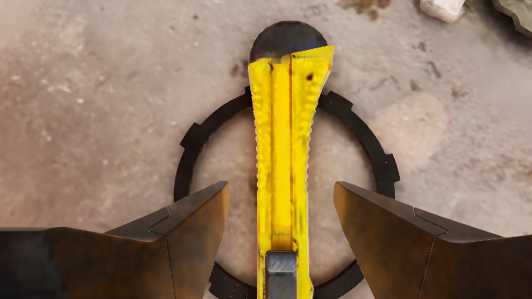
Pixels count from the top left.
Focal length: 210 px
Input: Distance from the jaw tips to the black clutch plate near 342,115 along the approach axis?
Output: 2.6 cm
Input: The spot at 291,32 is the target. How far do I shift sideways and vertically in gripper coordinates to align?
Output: 0.5 cm to the right; 7.3 cm up
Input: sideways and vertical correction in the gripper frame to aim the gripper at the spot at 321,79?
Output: 1.9 cm to the right; 5.1 cm up
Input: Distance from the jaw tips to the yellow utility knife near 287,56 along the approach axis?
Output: 2.3 cm
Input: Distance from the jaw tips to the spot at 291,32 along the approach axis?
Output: 2.8 cm
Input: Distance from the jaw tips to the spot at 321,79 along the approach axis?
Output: 1.9 cm
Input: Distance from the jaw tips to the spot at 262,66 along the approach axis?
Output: 2.1 cm
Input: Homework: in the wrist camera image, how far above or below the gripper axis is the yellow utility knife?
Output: 6.2 cm up
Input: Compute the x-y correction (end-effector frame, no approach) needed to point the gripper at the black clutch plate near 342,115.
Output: 3.4 cm to the right; 3.3 cm up
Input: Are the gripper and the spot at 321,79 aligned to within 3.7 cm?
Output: No
